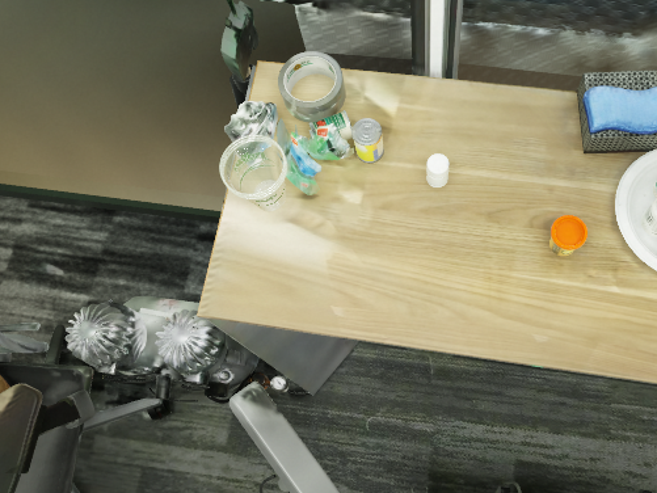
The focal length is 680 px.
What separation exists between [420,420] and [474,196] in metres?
1.101

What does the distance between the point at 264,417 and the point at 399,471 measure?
136.7 centimetres

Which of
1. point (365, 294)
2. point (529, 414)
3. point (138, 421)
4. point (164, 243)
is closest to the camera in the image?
point (365, 294)

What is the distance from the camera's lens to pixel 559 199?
103.3 cm

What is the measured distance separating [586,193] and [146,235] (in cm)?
161.2

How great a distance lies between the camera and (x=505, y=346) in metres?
0.974

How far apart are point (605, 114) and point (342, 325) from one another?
49.4 centimetres

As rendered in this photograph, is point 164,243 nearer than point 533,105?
No

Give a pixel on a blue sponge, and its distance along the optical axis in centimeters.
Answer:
(653, 119), 96.9 centimeters

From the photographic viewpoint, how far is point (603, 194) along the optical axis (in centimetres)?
102.6

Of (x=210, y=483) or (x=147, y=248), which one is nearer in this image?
(x=210, y=483)

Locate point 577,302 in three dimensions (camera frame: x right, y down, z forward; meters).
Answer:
(0.364, 0.081, 0.979)

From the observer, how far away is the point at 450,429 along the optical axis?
196.5cm

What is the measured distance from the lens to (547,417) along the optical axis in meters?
1.937

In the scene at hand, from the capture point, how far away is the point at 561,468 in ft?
6.196

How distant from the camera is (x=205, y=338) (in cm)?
155.2

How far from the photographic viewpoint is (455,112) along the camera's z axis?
1.105 meters

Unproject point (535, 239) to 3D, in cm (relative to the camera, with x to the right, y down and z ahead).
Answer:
(31.3, -1.1, 101.8)
